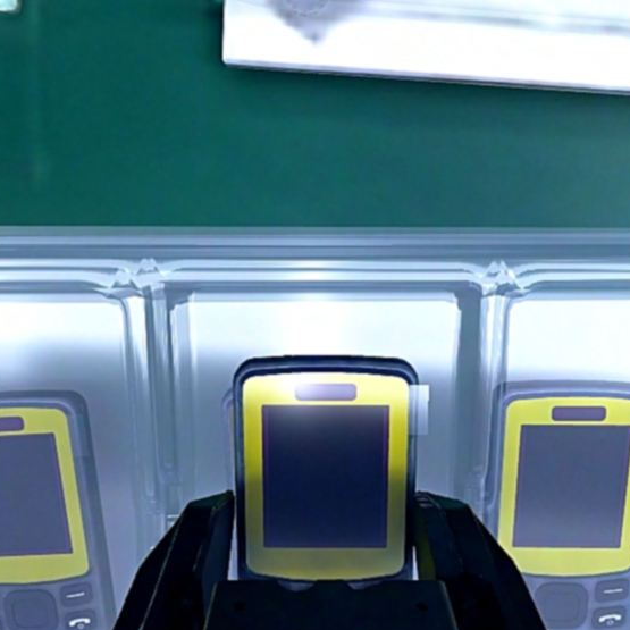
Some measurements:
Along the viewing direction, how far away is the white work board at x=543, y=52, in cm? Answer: 17cm
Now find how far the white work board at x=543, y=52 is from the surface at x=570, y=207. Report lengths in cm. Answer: 4cm
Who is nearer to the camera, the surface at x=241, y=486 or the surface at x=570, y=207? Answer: the surface at x=241, y=486
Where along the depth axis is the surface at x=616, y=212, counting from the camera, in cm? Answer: 19cm
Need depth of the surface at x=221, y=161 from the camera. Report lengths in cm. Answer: 19cm
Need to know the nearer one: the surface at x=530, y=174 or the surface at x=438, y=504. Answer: the surface at x=438, y=504
